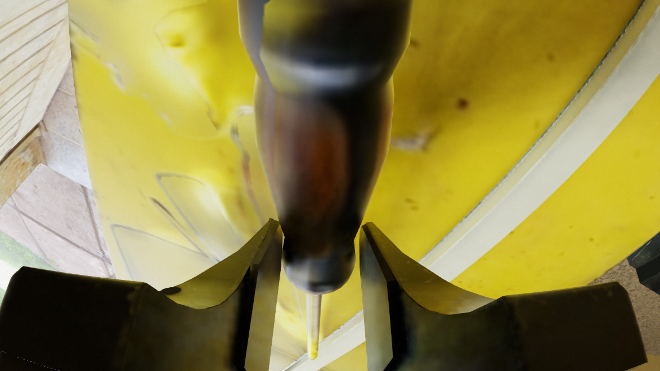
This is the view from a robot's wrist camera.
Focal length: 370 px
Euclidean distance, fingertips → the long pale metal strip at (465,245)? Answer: 10.5 cm
